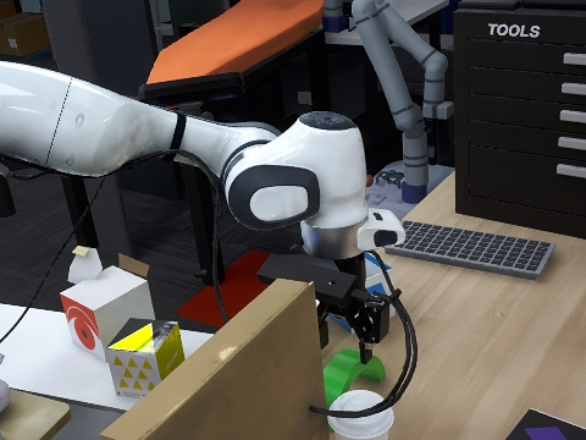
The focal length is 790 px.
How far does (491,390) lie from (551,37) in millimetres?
637

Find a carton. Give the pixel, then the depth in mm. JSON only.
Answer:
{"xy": [86, 314], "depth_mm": 1735}

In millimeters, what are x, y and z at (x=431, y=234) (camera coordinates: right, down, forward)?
(269, 27, 1555)

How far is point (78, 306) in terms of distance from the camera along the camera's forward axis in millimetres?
1743

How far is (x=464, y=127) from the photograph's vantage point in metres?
1.579

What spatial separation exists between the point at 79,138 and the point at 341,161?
307mm

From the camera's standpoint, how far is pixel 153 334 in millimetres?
1634

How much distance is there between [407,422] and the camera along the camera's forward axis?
111.3 centimetres

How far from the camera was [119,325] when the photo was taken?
1.764m

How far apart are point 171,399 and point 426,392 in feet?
1.729

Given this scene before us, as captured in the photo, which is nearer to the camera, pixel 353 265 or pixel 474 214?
pixel 353 265

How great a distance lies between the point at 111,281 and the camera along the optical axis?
5.936 feet

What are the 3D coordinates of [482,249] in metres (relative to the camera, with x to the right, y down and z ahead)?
(0.350, 0.055, 1.480)

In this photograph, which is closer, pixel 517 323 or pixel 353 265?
pixel 353 265

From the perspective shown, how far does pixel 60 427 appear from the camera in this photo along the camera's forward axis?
53.03 inches

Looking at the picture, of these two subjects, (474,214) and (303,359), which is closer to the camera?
(303,359)

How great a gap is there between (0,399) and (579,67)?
3.756 feet

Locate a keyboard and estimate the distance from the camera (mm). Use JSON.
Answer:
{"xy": [488, 257], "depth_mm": 1455}

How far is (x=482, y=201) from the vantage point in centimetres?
162.3
